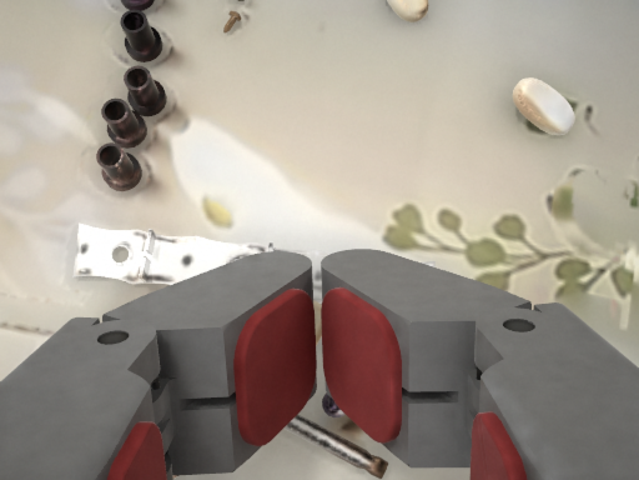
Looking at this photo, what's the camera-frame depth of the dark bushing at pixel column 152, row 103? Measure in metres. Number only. 0.217
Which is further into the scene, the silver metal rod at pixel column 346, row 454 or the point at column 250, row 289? silver metal rod at pixel column 346, row 454
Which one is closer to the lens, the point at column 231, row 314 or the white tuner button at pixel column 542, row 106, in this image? point at column 231, row 314
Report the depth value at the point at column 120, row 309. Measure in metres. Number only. 0.154
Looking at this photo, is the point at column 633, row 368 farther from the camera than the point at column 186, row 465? no
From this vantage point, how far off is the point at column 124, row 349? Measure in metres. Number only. 0.133
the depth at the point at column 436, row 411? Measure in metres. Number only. 0.150
